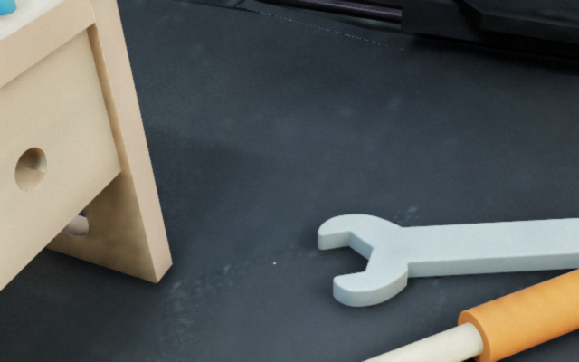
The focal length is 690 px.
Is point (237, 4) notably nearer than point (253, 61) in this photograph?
No

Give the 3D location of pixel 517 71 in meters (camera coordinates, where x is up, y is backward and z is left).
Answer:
(0.064, -0.404, -0.135)

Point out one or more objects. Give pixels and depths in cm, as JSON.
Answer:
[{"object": "light grey wrench", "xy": [388, 252], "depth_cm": 27.6}]

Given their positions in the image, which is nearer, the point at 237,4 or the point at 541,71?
the point at 541,71

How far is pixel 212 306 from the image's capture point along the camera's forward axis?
272 millimetres

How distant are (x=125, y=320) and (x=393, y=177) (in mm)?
142

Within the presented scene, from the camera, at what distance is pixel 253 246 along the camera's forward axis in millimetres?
298

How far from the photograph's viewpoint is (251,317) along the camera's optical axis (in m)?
0.27

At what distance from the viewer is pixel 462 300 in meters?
0.27

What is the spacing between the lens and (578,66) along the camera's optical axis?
0.41m

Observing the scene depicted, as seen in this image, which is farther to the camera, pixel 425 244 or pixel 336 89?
pixel 336 89

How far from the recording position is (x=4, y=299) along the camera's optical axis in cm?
28.0

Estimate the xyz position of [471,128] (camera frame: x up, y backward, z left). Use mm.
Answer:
(27, -360, -96)

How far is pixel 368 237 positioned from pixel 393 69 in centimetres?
16.1

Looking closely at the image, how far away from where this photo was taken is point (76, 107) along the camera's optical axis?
0.710ft

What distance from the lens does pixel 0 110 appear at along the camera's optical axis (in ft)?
0.61

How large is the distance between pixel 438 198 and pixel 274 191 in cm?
7.7

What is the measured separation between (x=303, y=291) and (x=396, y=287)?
0.04 metres
